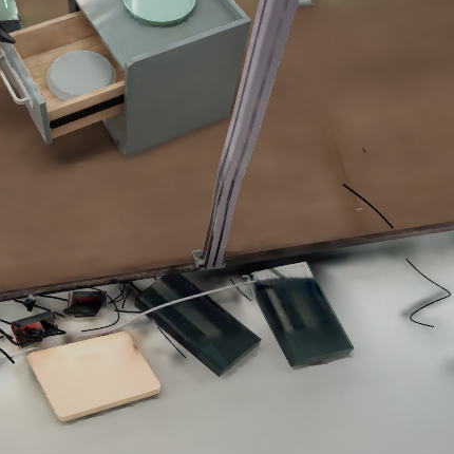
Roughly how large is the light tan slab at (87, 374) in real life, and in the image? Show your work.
Actual span: about 22.9 cm
Endpoints: (42, 388), (143, 358)
Apparent span = sqrt((143 - 42)^2 + (388 - 358)^2) = 105 px
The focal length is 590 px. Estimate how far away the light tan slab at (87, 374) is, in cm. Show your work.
Depth = focal length * actual span / apparent span = 590 * 22.9 / 105 = 128.7 cm
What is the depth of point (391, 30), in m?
1.998
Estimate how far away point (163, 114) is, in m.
1.588
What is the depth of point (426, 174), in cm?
168.3
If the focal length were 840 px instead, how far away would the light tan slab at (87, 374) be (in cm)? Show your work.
Depth = focal length * actual span / apparent span = 840 * 22.9 / 105 = 183.2 cm
